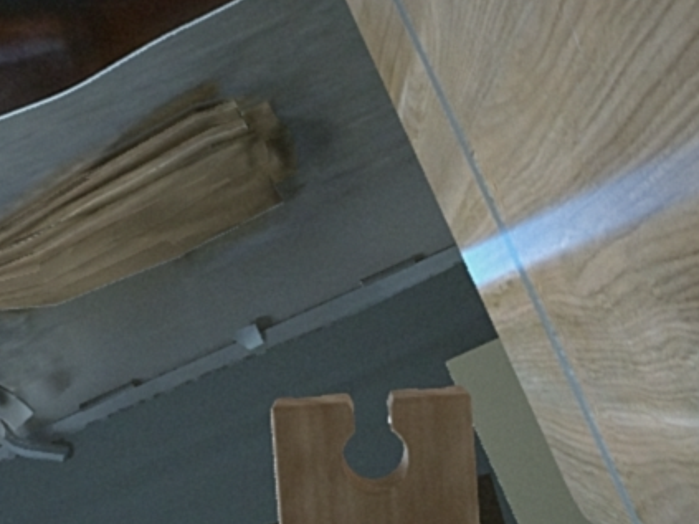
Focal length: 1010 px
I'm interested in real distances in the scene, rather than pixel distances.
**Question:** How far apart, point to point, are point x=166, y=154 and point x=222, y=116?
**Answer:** 0.14 m

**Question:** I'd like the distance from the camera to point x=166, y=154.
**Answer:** 2.03 m

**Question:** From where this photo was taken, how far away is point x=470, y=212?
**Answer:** 0.79 m

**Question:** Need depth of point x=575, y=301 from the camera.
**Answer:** 0.59 m

